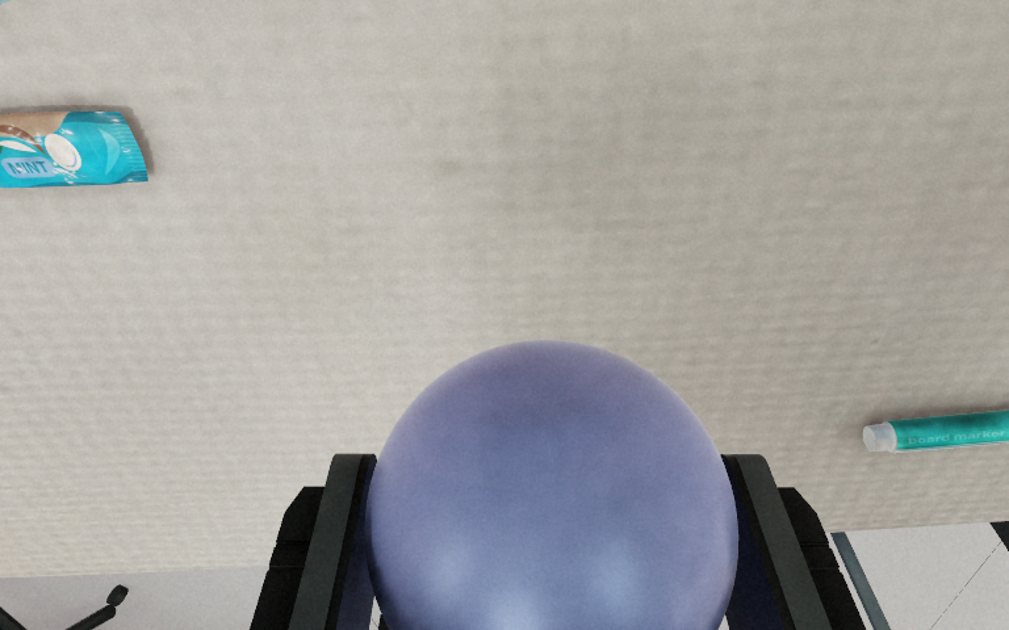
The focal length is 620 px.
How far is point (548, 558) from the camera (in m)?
0.080
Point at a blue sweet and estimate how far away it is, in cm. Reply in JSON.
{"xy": [111, 150], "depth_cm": 20.2}
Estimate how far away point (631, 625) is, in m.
0.081
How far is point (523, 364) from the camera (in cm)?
9.8
